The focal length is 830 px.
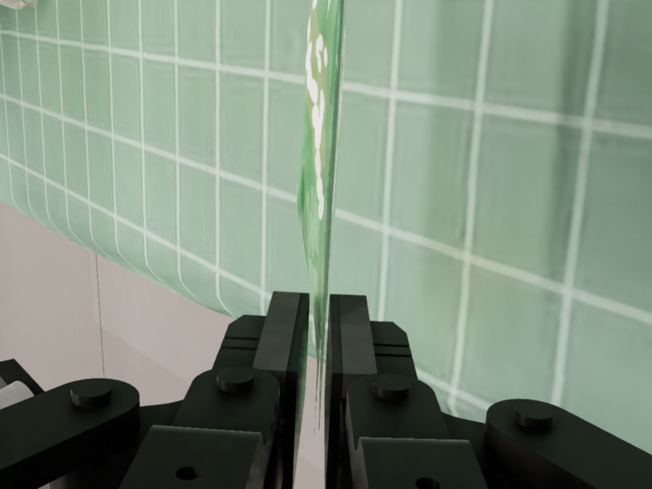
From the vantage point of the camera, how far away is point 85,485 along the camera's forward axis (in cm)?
10.5

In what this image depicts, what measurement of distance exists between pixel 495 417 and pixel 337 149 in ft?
0.20

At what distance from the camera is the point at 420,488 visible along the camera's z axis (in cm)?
8.5

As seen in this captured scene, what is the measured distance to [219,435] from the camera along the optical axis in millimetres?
91

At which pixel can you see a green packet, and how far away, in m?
(321,164), 0.145 m

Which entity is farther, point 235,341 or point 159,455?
point 235,341

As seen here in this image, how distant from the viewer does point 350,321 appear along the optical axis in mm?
140

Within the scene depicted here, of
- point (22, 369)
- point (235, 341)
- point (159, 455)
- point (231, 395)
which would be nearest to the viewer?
point (159, 455)

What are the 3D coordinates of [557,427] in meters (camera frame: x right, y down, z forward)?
(0.029, 0.023, 0.106)

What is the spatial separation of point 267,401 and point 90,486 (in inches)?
0.96

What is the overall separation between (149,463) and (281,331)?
0.170ft

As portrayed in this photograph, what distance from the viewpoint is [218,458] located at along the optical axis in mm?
86

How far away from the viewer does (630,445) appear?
0.10 metres

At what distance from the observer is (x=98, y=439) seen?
10.2cm

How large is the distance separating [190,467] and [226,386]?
0.03m

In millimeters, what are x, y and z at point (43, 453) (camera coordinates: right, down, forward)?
(-32, 24, 95)

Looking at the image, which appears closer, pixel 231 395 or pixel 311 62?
pixel 231 395

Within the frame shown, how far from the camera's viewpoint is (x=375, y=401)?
4.36 inches
